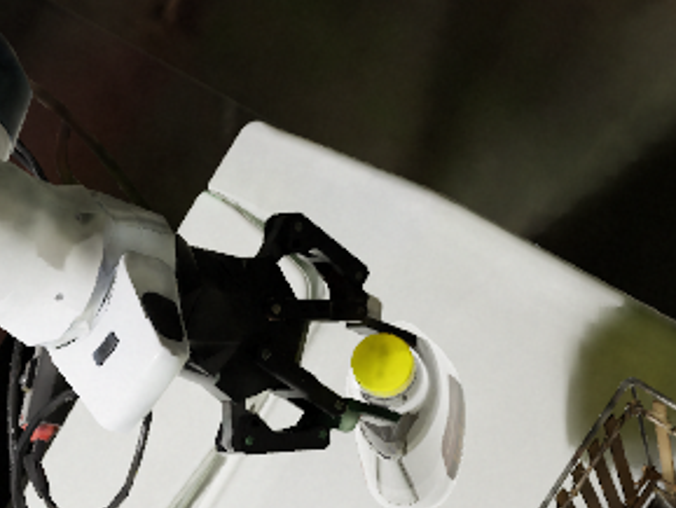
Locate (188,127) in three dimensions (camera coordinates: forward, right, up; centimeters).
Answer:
(409.3, -12.2, 10.3)

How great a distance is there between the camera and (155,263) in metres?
2.633

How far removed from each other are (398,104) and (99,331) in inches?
58.06

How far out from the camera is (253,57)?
161.51 inches

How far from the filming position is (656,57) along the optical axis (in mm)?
4066

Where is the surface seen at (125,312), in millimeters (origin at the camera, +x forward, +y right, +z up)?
(2614, -111, -30)

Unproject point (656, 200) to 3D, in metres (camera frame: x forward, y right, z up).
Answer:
(4.041, 0.256, 0.043)

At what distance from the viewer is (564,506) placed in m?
2.985

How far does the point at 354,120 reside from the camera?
13.392 ft

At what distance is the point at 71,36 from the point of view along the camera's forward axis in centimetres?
412.1

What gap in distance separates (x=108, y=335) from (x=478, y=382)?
0.524 m

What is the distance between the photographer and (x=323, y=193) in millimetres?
3170

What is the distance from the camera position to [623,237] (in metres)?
4.037

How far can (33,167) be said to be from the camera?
285.4cm
